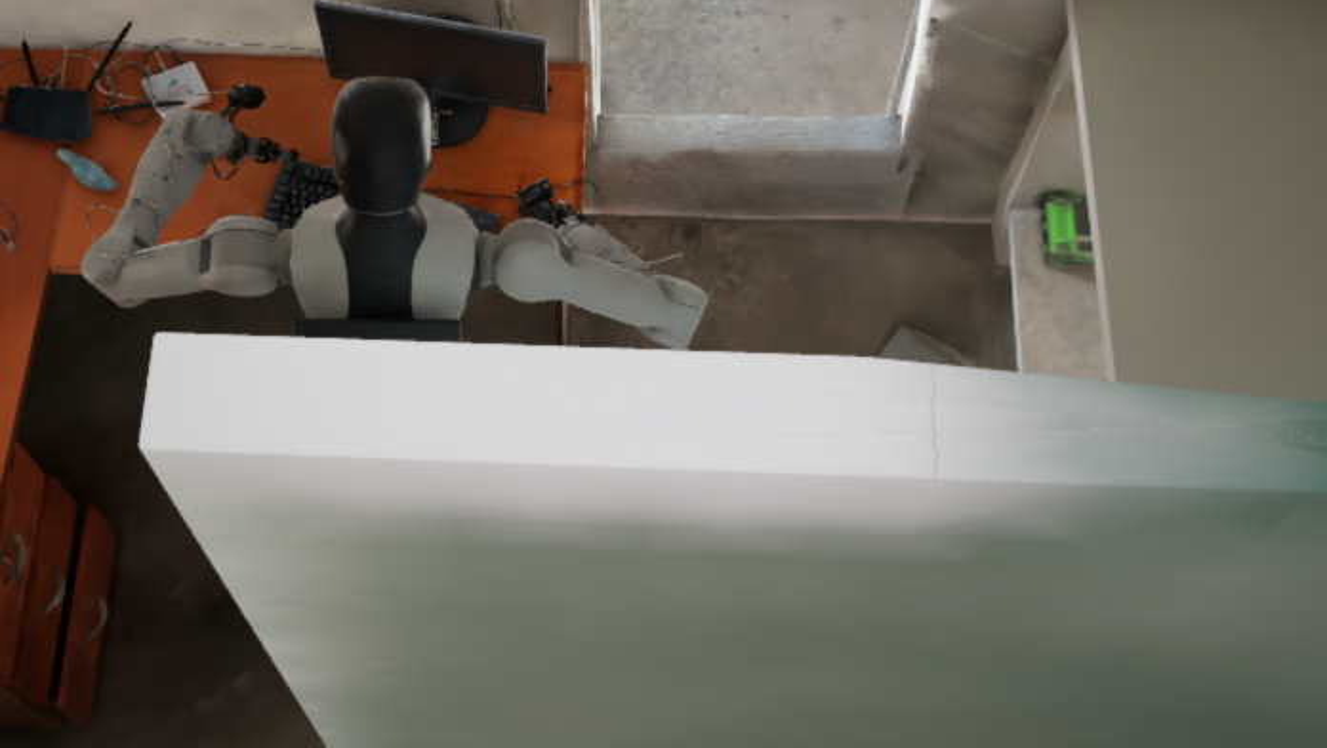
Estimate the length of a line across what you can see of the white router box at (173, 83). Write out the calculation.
True size ≈ 11.3 cm
Endpoints: (146, 94), (198, 74)
Apparent size = √((198 - 146)² + (94 - 74)²) = 56 px
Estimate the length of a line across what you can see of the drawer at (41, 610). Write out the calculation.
True size ≈ 43.7 cm
Endpoints: (28, 698), (62, 486)
Apparent size = √((62 - 28)² + (698 - 486)²) = 215 px
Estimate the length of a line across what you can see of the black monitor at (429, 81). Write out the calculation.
True size ≈ 46.5 cm
Endpoints: (326, 64), (546, 102)
Apparent size = √((546 - 326)² + (102 - 64)²) = 223 px
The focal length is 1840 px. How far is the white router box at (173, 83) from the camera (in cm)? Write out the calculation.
Depth = focal length · true size / apparent size = 1840 · 11.3 / 56 = 371.3 cm
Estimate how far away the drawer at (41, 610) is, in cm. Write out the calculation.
Depth = focal length · true size / apparent size = 1840 · 43.7 / 215 = 374.0 cm
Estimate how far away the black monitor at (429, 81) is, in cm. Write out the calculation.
Depth = focal length · true size / apparent size = 1840 · 46.5 / 223 = 383.7 cm
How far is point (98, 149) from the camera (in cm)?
382.9
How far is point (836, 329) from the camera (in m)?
4.57
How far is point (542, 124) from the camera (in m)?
3.93
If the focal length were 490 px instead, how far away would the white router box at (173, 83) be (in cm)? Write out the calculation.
Depth = focal length · true size / apparent size = 490 · 11.3 / 56 = 98.9 cm
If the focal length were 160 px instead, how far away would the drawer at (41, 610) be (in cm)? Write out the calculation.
Depth = focal length · true size / apparent size = 160 · 43.7 / 215 = 32.5 cm
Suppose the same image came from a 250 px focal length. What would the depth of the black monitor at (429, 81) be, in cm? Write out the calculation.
Depth = focal length · true size / apparent size = 250 · 46.5 / 223 = 52.1 cm
